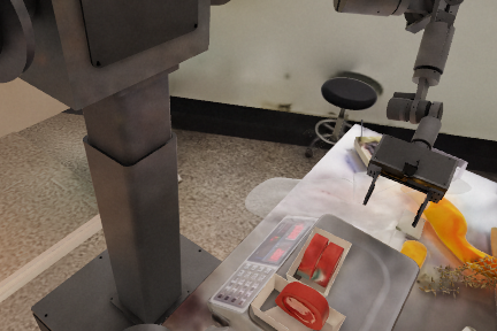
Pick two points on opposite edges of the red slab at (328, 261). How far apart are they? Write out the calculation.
Physical span: about 8.3 cm
Edge pixels: (318, 283), (337, 245)
Span in the image = sqrt((337 - 318)^2 + (283 - 245)^2) = 42 px
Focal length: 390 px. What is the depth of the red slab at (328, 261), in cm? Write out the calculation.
Depth = focal length * physical span / span in the image = 390 * 8.3 / 42 = 77.1 cm
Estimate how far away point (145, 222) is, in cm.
91.0
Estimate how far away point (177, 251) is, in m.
1.108
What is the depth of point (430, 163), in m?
0.841
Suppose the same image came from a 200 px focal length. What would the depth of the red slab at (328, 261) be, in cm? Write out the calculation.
Depth = focal length * physical span / span in the image = 200 * 8.3 / 42 = 39.5 cm
